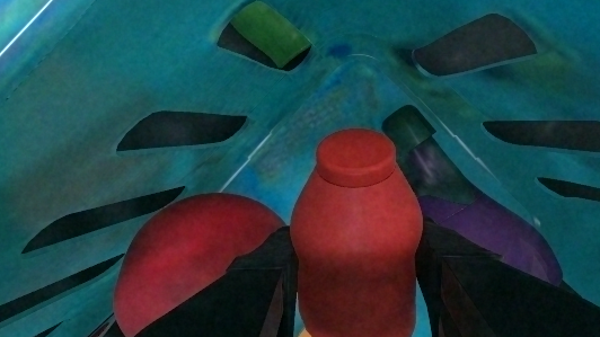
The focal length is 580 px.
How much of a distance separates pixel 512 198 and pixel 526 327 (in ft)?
0.434

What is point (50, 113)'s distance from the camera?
0.093 metres

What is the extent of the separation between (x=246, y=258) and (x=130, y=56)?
0.051 metres

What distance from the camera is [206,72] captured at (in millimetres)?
130

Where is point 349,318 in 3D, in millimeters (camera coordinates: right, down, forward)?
(12, 35, 137)

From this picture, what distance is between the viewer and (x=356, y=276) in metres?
0.127

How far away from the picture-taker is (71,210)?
134 mm

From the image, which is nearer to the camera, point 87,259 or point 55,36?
point 55,36

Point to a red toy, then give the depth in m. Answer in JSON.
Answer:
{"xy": [372, 258], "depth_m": 0.124}

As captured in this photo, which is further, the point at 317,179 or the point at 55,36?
the point at 317,179

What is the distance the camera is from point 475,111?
18.6cm

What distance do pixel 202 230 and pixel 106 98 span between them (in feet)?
0.253

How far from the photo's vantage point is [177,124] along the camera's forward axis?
21.1cm

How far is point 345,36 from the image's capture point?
0.194m

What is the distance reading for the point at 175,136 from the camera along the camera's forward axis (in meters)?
0.212

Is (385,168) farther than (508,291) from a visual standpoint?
Yes

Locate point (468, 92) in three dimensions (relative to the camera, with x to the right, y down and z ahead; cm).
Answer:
(5.2, -2.3, 17.6)

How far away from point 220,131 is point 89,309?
0.267 ft
